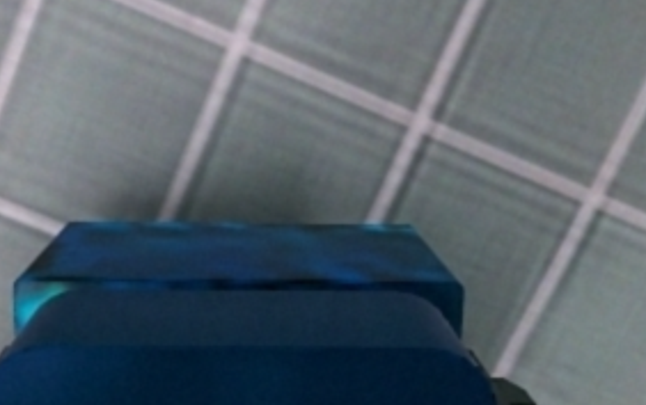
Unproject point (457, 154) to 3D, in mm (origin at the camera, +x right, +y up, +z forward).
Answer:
(26, 9, 180)

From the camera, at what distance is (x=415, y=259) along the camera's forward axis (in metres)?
0.139

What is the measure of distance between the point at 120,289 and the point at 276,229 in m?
0.040

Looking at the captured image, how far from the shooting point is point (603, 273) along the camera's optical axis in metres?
0.188

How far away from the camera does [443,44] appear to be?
0.577 feet

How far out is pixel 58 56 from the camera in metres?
0.170

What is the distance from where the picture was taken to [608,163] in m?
0.183

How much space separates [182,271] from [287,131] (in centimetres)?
5.6

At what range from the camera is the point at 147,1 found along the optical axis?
16.9 centimetres

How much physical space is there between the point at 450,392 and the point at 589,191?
92mm

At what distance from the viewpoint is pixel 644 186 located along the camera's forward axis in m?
0.185

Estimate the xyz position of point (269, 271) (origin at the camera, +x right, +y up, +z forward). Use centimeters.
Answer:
(-0.8, -1.0, 12.9)

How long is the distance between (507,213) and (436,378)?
85 mm

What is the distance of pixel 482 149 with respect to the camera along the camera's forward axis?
0.593ft

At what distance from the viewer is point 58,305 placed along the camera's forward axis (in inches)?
4.52

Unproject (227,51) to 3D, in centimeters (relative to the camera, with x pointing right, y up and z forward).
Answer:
(-1.8, 2.9, 17.2)

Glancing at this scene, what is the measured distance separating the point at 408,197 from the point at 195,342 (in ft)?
0.284
